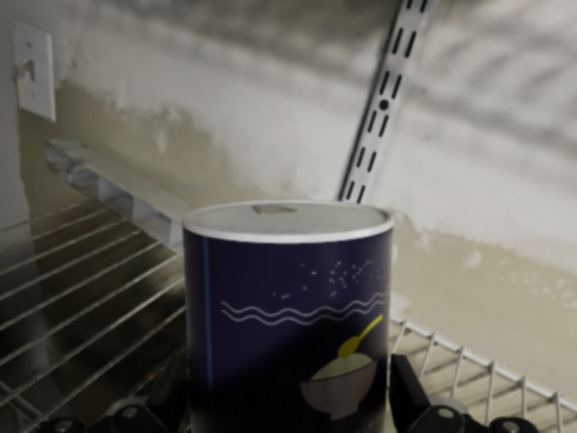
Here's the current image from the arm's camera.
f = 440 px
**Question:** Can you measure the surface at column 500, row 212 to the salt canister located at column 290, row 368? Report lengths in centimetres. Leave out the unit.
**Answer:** 27.4

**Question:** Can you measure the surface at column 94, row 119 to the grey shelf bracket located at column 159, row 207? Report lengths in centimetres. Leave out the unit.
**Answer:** 20.3

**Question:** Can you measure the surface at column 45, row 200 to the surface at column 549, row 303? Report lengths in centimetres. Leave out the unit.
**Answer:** 63.1

